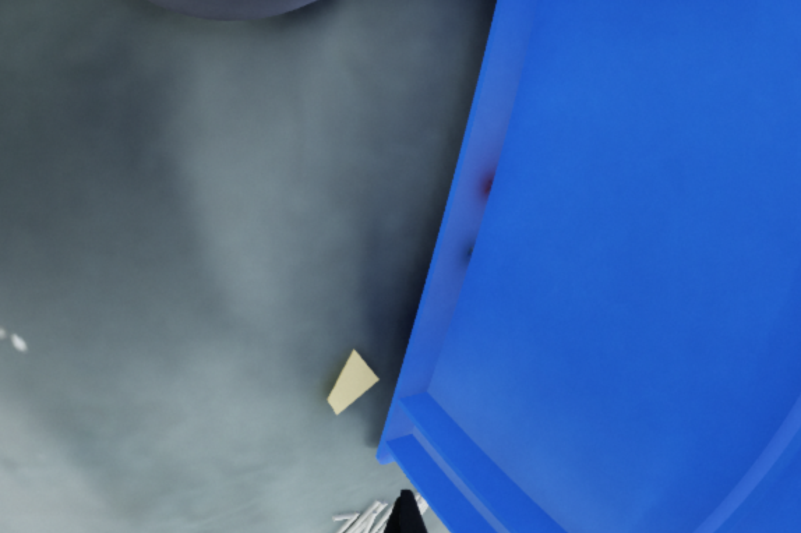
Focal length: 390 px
- Compute the depth of the spot at [236, 388] in camera coordinates. (in m)
- Maybe 0.129 m.
- What's the left/right, up/down, in/out move that gets the jaws onto the yellow paper scrap, in m?
- Should be 0.020 m to the left, 0.004 m up and 0.062 m forward.
- What side-to-side motion aligns the claw with the spot at [443, 363], in m?
- 0.017 m to the right.
- alignment move for the spot at [236, 388], in m?
- Needs 0.064 m to the left and 0.018 m up to point at the spot at [236, 388].
